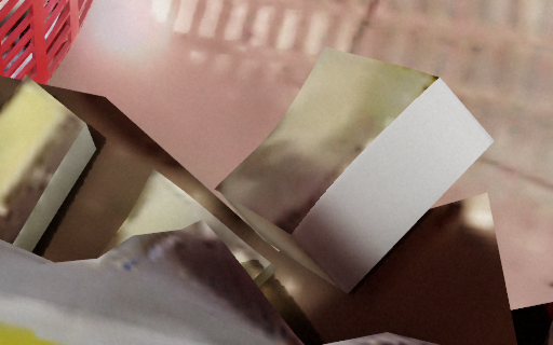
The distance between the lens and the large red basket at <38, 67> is 0.968 metres.
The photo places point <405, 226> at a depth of 0.583 metres.
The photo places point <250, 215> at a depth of 0.572 metres.
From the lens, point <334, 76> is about 0.582 metres away.
